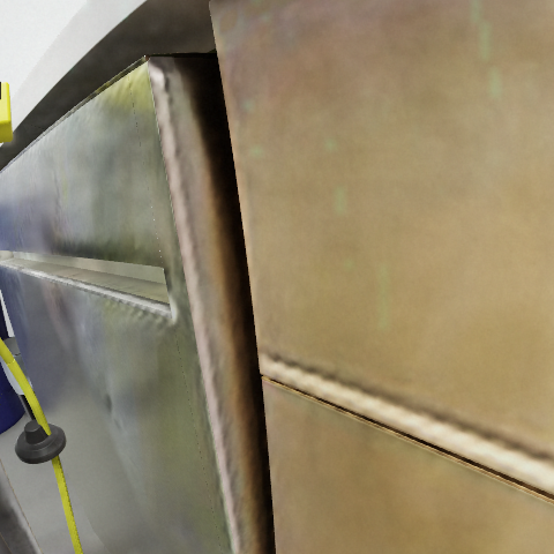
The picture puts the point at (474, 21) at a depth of 3.9 in.
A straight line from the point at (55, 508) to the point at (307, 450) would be 43.3 in long.
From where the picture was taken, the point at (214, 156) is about 7.5 in away.
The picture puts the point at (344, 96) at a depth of 5.4 in.
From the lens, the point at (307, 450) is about 7.6 in away.
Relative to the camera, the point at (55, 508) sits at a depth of 37.6 in.
